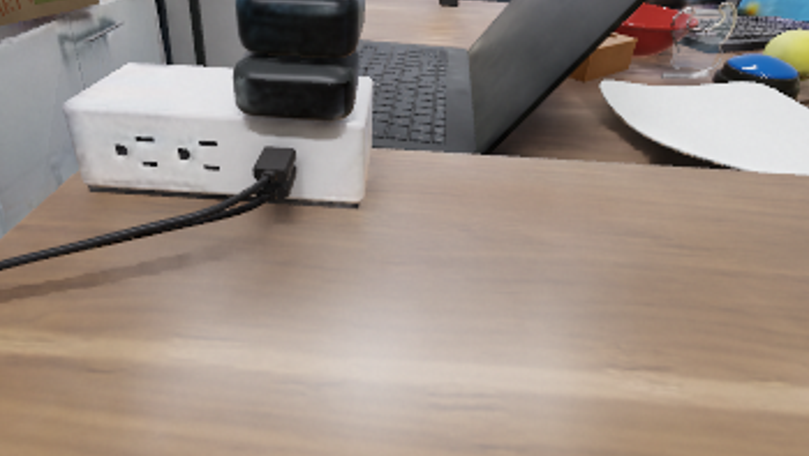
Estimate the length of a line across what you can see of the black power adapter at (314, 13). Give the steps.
Actual size ≈ 5.4 cm
Edges: (235, 13), (364, 13)
Size in pixels = 364 − 235 = 129 px
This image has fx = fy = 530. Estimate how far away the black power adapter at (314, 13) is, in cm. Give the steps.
Depth = focal length × actual size / size in pixels = 530 × 5.4 / 129 = 22.2 cm
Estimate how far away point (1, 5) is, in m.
1.149
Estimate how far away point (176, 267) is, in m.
0.222
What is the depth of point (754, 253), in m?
0.252
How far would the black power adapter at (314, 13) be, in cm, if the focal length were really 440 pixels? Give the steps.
Depth = focal length × actual size / size in pixels = 440 × 5.4 / 129 = 18.4 cm
